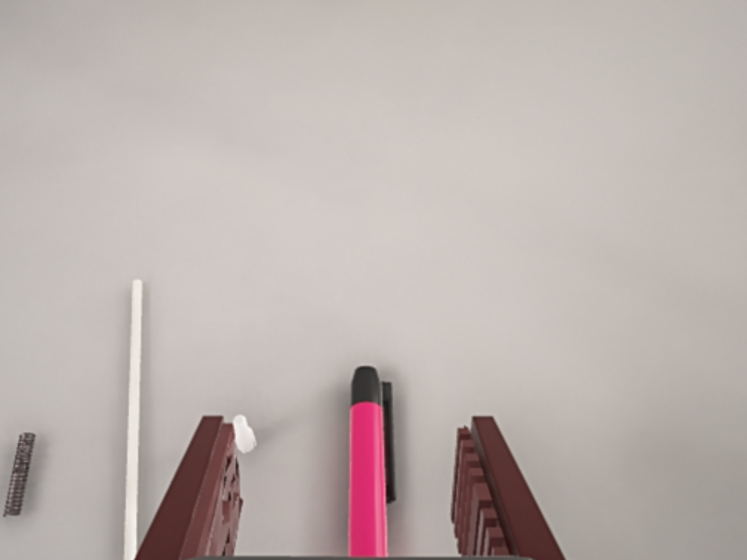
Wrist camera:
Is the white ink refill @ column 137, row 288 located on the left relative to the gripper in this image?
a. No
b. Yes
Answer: b
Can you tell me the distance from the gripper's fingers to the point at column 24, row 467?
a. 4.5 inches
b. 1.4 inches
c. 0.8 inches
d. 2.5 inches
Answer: a
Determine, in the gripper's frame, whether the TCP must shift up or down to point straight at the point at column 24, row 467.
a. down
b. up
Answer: a
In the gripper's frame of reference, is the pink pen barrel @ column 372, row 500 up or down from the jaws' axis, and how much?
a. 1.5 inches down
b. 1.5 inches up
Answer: a
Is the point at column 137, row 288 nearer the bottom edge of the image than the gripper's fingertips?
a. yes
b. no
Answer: b
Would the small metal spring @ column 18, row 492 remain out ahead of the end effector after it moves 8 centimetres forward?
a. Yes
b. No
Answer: b
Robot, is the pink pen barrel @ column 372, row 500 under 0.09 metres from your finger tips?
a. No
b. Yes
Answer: b
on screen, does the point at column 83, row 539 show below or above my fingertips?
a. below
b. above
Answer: a
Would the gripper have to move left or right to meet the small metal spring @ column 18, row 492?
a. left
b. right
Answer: a
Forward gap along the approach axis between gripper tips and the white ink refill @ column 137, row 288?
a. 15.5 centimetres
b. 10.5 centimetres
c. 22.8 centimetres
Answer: b
